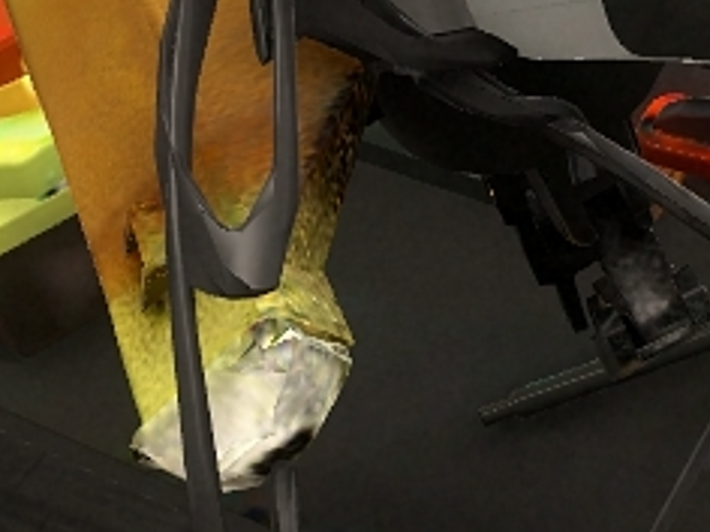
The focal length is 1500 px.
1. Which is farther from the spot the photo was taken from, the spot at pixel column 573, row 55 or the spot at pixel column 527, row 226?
the spot at pixel column 527, row 226
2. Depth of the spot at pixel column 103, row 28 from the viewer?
31.6 cm
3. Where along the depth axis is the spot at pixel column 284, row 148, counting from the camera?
21.2 cm
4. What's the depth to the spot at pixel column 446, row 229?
54.8 cm
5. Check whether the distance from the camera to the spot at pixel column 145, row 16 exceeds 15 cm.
yes
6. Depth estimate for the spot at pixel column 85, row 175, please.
30.6 cm
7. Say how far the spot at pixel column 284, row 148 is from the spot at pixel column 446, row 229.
33.8 cm
